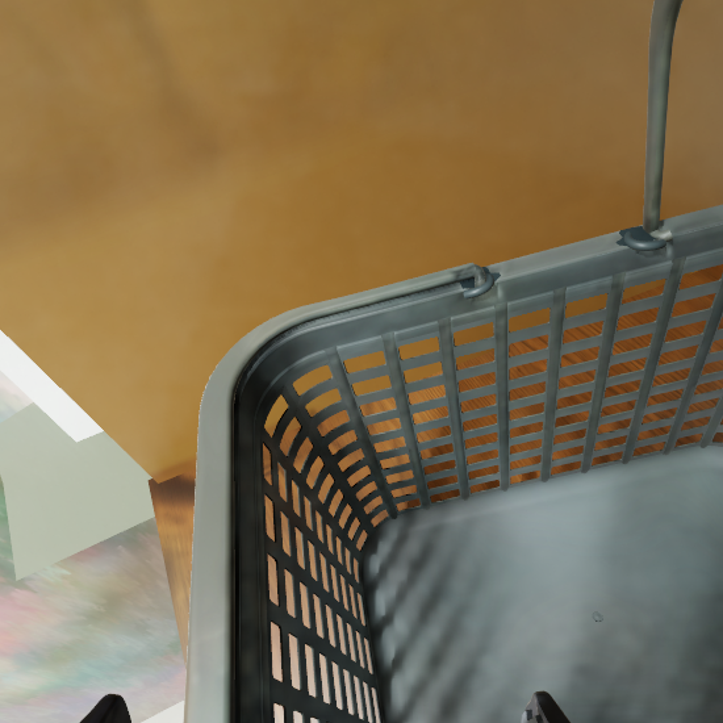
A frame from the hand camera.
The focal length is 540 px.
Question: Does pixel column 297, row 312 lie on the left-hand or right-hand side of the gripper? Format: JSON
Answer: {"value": "left"}

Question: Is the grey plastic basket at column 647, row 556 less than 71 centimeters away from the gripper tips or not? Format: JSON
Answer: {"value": true}

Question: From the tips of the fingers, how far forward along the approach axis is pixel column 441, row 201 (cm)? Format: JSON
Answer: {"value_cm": 42.8}

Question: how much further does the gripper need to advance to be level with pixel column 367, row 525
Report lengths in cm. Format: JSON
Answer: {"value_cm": 30.5}

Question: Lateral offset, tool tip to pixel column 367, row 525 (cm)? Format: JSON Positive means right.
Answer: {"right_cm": 1.9}

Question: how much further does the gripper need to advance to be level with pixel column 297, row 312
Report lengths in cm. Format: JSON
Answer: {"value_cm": 25.1}

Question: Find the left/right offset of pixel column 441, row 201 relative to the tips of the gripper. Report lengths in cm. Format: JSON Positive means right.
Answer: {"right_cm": 8.3}

